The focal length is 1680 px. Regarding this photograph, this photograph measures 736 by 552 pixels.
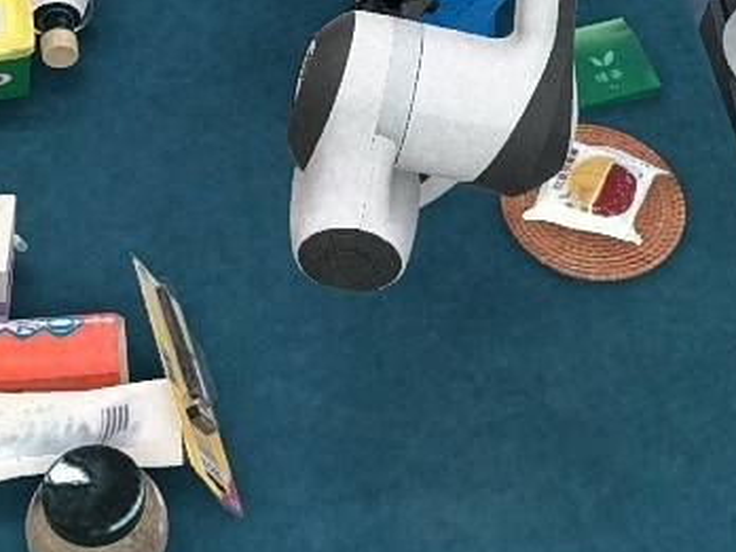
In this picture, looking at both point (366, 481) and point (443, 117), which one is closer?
point (443, 117)

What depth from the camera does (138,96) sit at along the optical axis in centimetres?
141.4

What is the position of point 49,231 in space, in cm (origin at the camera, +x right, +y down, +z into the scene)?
(-24.9, -3.5, 133.3)

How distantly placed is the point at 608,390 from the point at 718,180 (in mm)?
236

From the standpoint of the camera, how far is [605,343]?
1.321m

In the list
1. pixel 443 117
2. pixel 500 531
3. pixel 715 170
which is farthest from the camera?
pixel 715 170

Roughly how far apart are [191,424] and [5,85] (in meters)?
0.370

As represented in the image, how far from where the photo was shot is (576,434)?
127.4 centimetres

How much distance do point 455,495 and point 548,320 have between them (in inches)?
6.87

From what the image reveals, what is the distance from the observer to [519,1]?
1084mm

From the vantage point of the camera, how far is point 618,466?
126.3 centimetres

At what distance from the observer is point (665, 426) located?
4.215 ft

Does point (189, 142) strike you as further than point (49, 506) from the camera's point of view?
Yes

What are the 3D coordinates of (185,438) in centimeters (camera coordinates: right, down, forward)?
(-12.3, 11.0, 114.1)

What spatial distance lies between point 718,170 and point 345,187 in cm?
46.9

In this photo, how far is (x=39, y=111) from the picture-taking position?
4.581 ft

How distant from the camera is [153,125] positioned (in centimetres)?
139.8
